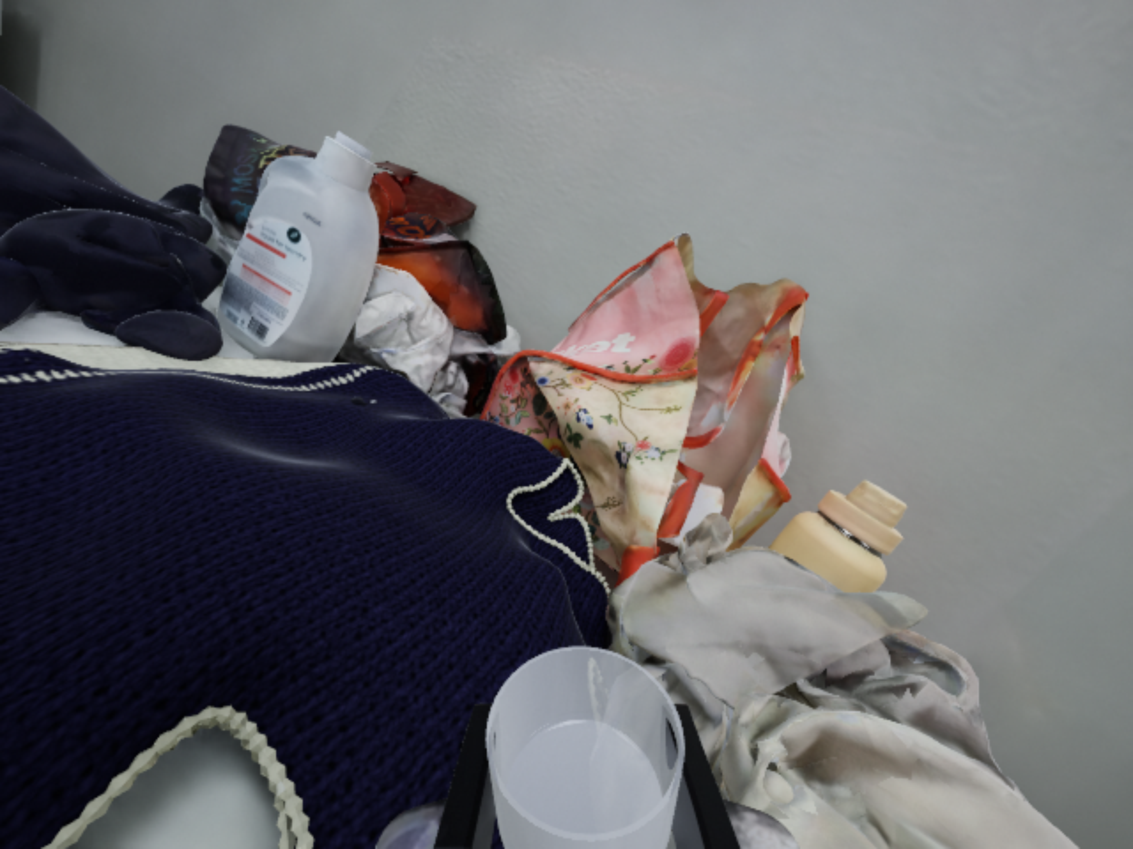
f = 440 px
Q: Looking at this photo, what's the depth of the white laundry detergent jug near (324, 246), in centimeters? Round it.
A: 51
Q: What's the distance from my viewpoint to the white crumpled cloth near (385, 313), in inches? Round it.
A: 23
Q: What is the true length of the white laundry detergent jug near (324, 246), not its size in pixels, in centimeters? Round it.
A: 28
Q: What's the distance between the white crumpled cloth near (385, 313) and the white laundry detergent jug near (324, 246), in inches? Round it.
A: 4
